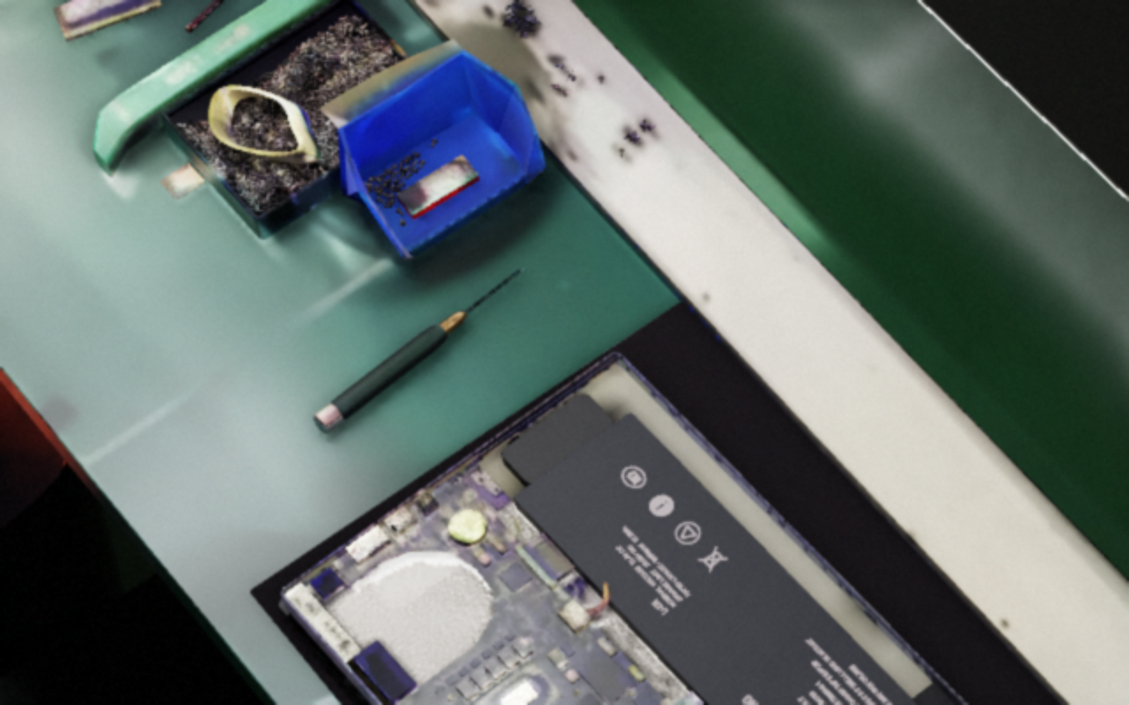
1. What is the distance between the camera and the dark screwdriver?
Along the camera's viewing axis, the dark screwdriver is 2.45 m out.
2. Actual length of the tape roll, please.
The overall length of the tape roll works out to 0.07 m.
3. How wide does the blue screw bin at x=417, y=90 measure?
The blue screw bin at x=417, y=90 measures 0.12 m across.
